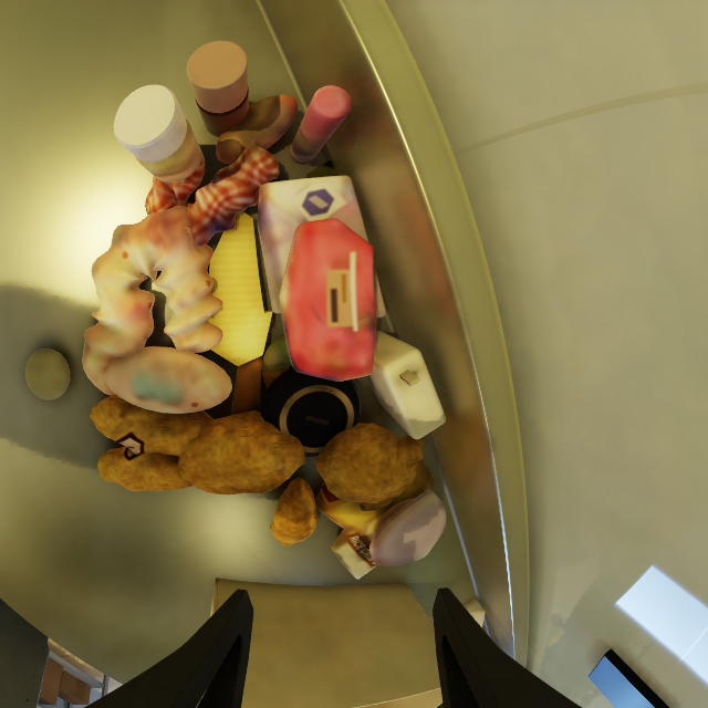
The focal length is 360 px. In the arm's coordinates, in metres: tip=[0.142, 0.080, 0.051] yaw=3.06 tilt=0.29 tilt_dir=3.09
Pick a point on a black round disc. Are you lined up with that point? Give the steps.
Black round disc: pixel (298, 398)
Spot straight below the gripper: (285, 419)
Gap right in the image ≈ 0.009 m
Gap up in the image ≈ 0.014 m
Image right, in the arm's axes = (cos(yaw), sin(yaw)) = (cos(3.06), sin(3.06)) = (-0.997, 0.082)
Image up, in the arm's axes = (-sin(yaw), cos(yaw)) = (-0.082, -0.997)
Move = gap right × image right + gap up × image up = 0.009 × (-0.997, 0.082) + 0.014 × (-0.082, -0.997) = (-0.010, -0.013) m
New position = tip + move = (0.142, 0.080) + (-0.010, -0.013) = (0.132, 0.067) m
Length of the move = √((-0.010)² + (-0.013)²) = 0.016 m
Lined up (within 0.02 m)? 0.016 < 0.02, so yes
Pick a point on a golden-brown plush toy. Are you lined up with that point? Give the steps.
Golden-brown plush toy: pixel (237, 451)
Spot straight below the gripper: (285, 419)
Gap right in the image ≈ -0.032 m
Gap up in the image ≈ -0.011 m
Image right, in the arm's axes = (cos(yaw), sin(yaw)) = (cos(3.06), sin(3.06)) = (-0.997, 0.082)
Image up, in the arm's axes = (-sin(yaw), cos(yaw)) = (-0.082, -0.997)
Move = gap right × image right + gap up × image up = -0.032 × (-0.997, 0.082) + (-0.011) × (-0.082, -0.997) = (0.033, 0.008) m
New position = tip + move = (0.142, 0.080) + (0.033, 0.008) = (0.175, 0.088) m
Length of the move = √(0.033² + 0.008²) = 0.034 m
Lined up (within 0.02 m)? 0.034 ≥ 0.02, so no
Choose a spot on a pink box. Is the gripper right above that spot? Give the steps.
Pink box: pixel (346, 325)
Spot straight below the gripper: (285, 419)
Gap right in the image ≈ 0.034 m
Gap up in the image ≈ 0.063 m
Image right, in the arm's axes = (cos(yaw), sin(yaw)) = (cos(3.06), sin(3.06)) = (-0.997, 0.082)
Image up, in the arm's axes = (-sin(yaw), cos(yaw)) = (-0.082, -0.997)
Move = gap right × image right + gap up × image up = 0.034 × (-0.997, 0.082) + 0.063 × (-0.082, -0.997) = (-0.039, -0.060) m
New position = tip + move = (0.142, 0.080) + (-0.039, -0.060) = (0.103, 0.020) m
Length of the move = √((-0.039)² + (-0.060)²) = 0.072 m
Lined up (within 0.02 m)? 0.072 ≥ 0.02, so no
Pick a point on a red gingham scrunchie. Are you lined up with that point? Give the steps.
Red gingham scrunchie: pixel (209, 219)
Spot straight below the gripper: (285, 419)
Gap right in the image ≈ -0.037 m
Gap up in the image ≈ 0.123 m
Image right, in the arm's axes = (cos(yaw), sin(yaw)) = (cos(3.06), sin(3.06)) = (-0.997, 0.082)
Image up, in the arm's axes = (-sin(yaw), cos(yaw)) = (-0.082, -0.997)
Move = gap right × image right + gap up × image up = -0.037 × (-0.997, 0.082) + 0.123 × (-0.082, -0.997) = (0.027, -0.126) m
New position = tip + move = (0.142, 0.080) + (0.027, -0.126) = (0.169, -0.046) m
Length of the move = √(0.027² + (-0.126)²) = 0.129 m
Lined up (within 0.02 m)? 0.129 ≥ 0.02, so no
